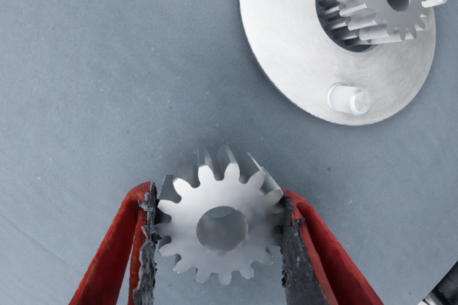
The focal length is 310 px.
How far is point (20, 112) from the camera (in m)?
0.170
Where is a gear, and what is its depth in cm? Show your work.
Location: (201, 192)
Opposite edges: (156, 203), (277, 226)
Size in pixels = √((277 - 156)² + (226 - 203)²) = 123 px
Physical size ≈ 3.7 cm
Depth = focal length · physical size / size in pixels = 310 · 3.7 / 123 = 9.3 cm
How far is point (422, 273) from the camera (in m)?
0.206
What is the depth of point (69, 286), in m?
0.206
